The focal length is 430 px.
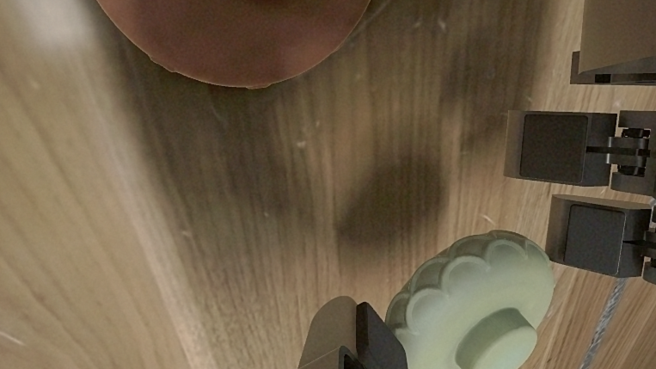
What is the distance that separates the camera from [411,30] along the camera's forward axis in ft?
0.54

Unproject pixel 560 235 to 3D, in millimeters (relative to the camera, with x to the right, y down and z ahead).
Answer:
(80, 17, 148)

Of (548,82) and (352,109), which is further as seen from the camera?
(548,82)

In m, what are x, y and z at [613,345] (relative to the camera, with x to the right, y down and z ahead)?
(0.321, 0.180, 0.485)

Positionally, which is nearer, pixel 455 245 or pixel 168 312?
pixel 455 245

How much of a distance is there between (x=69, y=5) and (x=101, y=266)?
9.1cm

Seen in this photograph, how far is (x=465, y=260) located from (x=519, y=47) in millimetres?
117

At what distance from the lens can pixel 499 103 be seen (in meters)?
0.21

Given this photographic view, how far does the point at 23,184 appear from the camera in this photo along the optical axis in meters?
0.13

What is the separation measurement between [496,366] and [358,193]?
8.9cm

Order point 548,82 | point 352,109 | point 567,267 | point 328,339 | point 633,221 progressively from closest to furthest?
point 328,339 → point 633,221 → point 352,109 → point 548,82 → point 567,267

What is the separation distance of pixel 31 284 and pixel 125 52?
0.290 feet

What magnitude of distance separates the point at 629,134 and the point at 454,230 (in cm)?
12.4

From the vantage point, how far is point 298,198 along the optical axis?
0.18 m

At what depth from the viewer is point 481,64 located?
7.41 inches

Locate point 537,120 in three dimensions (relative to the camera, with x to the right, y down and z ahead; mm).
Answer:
(67, -20, 135)

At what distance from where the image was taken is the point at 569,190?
10.83 inches

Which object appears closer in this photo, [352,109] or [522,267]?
[522,267]

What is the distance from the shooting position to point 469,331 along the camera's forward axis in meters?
0.13

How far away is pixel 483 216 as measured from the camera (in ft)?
0.81

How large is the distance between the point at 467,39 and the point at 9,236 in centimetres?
18.2

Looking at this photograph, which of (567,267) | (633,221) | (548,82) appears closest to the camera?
(633,221)

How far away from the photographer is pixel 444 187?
0.723ft
